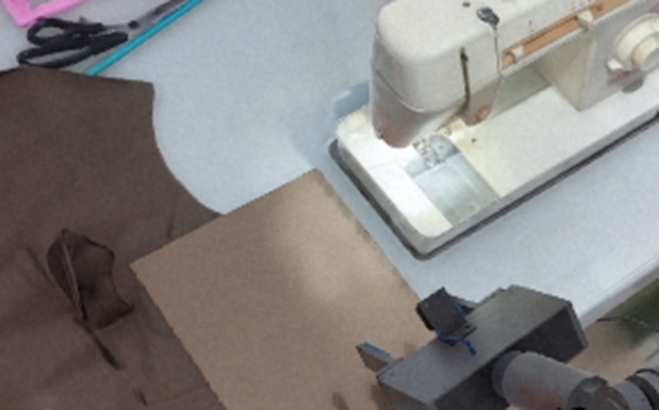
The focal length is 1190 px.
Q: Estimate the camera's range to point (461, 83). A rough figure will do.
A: 1.1 m
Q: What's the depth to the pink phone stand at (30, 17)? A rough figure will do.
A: 1.5 m
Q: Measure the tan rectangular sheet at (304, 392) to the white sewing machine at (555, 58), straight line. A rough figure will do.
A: 0.4 m
